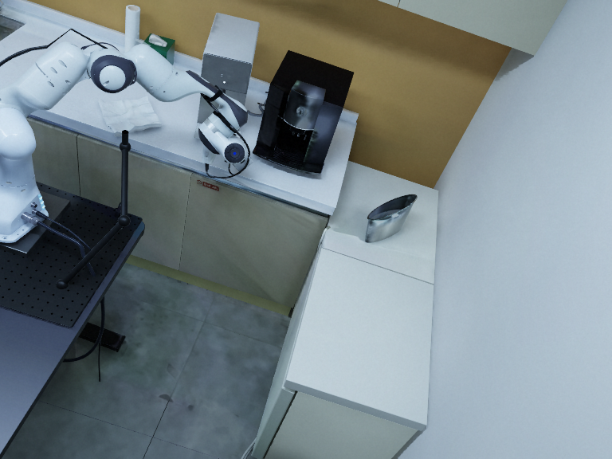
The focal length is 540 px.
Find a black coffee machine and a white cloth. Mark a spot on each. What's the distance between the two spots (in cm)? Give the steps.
Black coffee machine: pixel (304, 103), depth ≈ 195.1 cm
White cloth: pixel (144, 116), depth ≈ 215.5 cm
Offset in the image plane ≈ 64.3 cm
Depth offset = 215.5 - 195.1 = 20.4 cm
Distance = √(offset in the image plane² + depth offset²) = √(64.3² + 20.4²) = 67.5 cm
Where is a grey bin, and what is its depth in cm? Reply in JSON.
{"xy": [395, 219], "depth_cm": 214.8}
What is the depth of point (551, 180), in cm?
140.5
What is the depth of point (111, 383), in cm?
226.5
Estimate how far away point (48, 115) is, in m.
2.062
